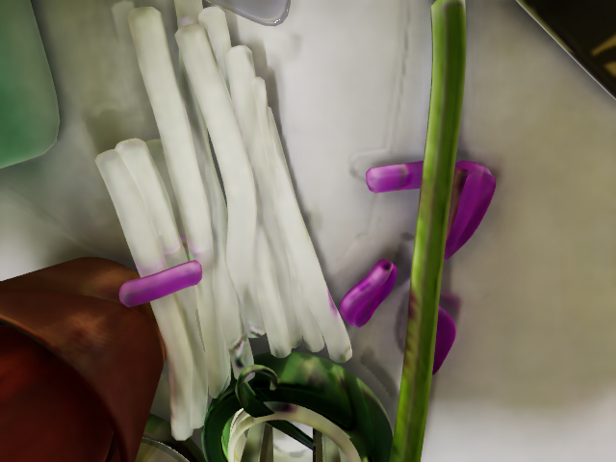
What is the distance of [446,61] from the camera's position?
3.60 inches

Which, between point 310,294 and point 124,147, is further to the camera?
point 310,294

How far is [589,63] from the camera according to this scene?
0.09m

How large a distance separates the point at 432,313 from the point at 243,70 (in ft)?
0.26

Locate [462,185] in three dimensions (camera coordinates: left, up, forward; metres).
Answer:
(-0.040, 0.012, 0.099)

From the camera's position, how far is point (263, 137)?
106 mm

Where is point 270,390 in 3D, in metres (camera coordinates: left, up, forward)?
(0.012, -0.051, 0.123)

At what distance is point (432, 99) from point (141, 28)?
0.07 meters

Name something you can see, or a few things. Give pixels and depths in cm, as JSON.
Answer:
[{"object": "long green stem", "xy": [437, 192], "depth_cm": 9.8}, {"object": "brown pot", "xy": [111, 334], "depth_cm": 10.6}]

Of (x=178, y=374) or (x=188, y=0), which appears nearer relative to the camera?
(x=188, y=0)

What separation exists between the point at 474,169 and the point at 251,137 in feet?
0.19

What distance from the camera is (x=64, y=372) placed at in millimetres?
91

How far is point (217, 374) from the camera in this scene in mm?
131

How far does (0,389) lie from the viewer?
7.7cm

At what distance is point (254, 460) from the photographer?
11.8 cm

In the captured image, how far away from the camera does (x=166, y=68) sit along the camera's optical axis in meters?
0.10
